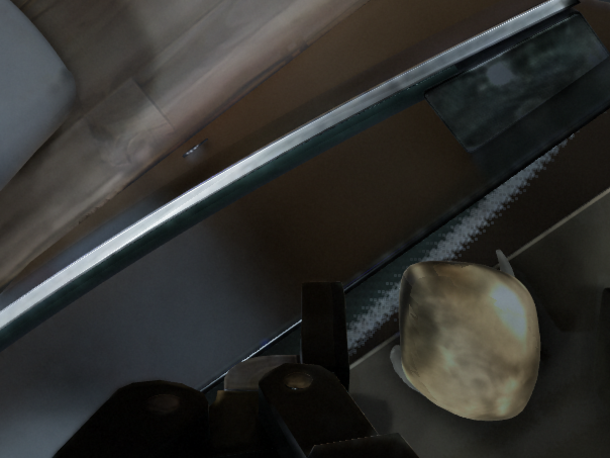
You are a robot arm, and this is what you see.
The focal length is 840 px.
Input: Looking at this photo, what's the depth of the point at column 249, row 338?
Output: approx. 266 millimeters
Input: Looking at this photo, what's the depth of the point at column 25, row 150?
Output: approx. 857 millimeters
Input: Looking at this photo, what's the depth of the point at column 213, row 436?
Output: approx. 117 millimeters
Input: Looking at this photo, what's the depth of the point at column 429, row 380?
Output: approx. 168 millimeters
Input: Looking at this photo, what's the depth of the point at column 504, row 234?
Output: approx. 184 millimeters
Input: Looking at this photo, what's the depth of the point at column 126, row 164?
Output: approx. 1115 millimeters
